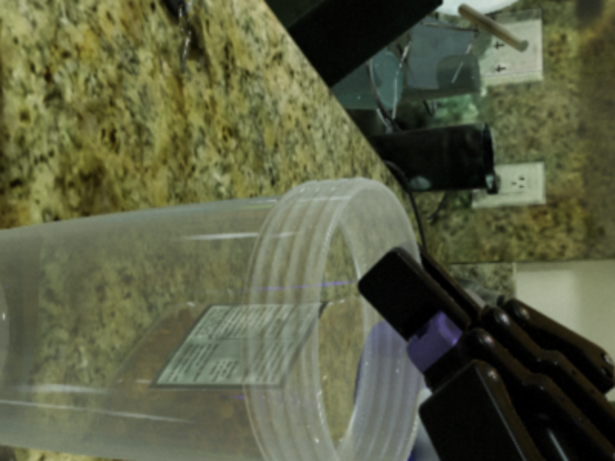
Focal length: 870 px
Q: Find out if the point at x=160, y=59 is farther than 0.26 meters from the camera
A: yes
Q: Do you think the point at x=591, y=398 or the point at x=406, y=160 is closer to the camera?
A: the point at x=591, y=398
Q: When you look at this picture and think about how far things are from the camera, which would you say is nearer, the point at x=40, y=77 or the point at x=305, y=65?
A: the point at x=40, y=77
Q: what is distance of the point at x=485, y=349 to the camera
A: 0.285 meters
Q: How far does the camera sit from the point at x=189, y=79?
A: 0.617 meters
